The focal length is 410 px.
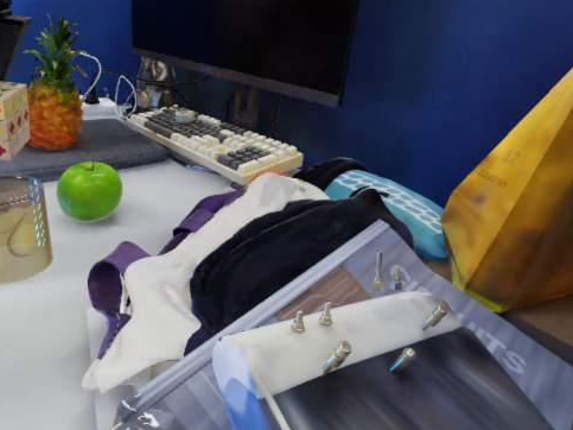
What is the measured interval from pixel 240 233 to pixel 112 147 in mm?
455

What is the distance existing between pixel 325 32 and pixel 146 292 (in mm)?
401

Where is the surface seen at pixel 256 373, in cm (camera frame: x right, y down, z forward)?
(-1.5, 7.4, 19.8)

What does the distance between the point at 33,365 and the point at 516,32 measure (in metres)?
0.60

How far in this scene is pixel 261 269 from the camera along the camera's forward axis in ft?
1.14

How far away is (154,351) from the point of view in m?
0.28

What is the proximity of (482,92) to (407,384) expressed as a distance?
1.422ft

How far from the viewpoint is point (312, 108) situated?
29.59 inches

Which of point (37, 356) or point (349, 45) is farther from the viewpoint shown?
point (349, 45)

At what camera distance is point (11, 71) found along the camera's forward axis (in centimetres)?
93.2

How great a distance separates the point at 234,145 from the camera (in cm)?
74.2

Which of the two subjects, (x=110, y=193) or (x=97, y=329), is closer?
(x=97, y=329)

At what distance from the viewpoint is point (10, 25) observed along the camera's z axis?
0.35 m

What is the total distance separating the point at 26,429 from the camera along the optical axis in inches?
10.45

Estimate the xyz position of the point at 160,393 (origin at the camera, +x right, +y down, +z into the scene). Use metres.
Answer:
(-0.077, 0.107, 0.250)

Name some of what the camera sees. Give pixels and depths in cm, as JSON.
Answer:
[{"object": "pineapple", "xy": [51, 94], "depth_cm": 63.7}, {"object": "yellow paper bag", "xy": [535, 201], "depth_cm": 34.6}, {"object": "green apple", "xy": [88, 195], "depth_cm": 48.0}, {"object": "cup", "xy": [21, 246], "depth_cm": 38.1}]

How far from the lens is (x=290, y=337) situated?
222 mm

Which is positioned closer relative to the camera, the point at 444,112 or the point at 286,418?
the point at 286,418
